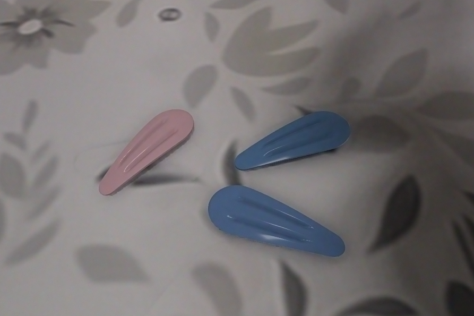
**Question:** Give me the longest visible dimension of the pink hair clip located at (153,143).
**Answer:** That's around 4 centimeters.

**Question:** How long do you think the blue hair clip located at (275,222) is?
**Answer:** Roughly 4 centimeters.

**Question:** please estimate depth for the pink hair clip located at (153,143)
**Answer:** Around 10 centimeters.

